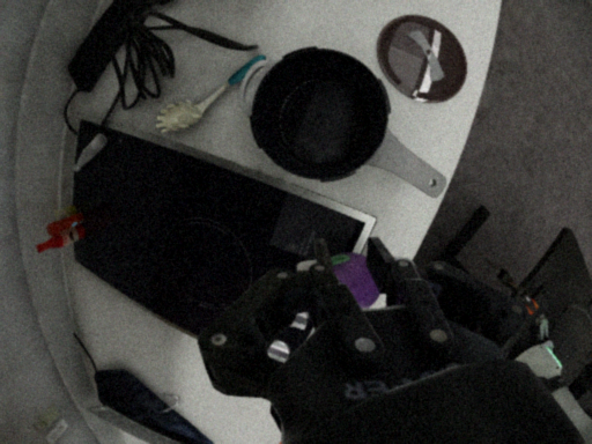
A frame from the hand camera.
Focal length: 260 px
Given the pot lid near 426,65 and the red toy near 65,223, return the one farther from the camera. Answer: The red toy.
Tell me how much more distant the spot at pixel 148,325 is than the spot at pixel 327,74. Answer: 0.162 m.
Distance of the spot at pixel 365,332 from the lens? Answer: 0.076 m.
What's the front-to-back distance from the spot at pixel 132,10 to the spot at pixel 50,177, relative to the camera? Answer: 0.099 m.
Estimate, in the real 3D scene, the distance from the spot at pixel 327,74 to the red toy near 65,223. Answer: 0.455 m.
